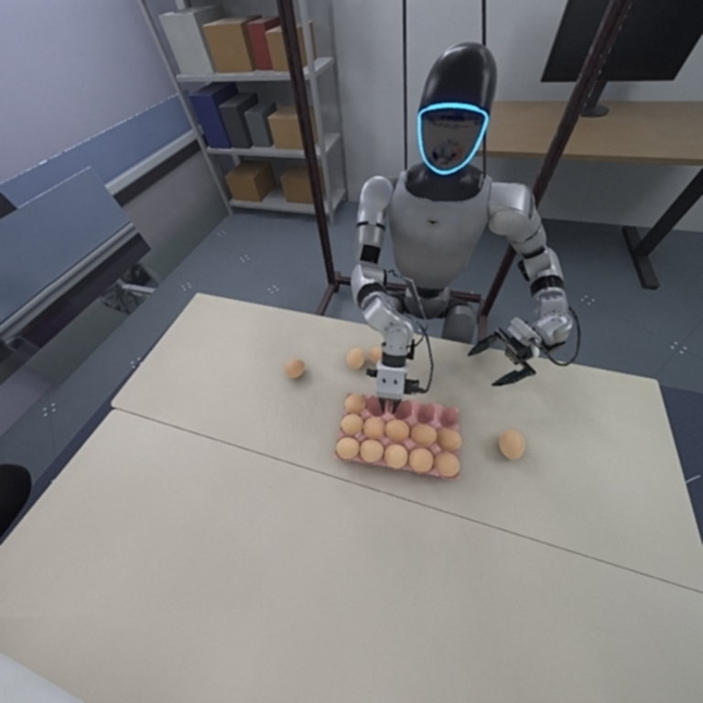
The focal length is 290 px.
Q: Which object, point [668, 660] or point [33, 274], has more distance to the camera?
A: point [33, 274]
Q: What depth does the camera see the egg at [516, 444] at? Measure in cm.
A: approximately 54 centimetres
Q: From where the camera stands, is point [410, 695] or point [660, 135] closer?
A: point [410, 695]
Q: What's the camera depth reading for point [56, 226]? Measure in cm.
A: approximately 103 centimetres
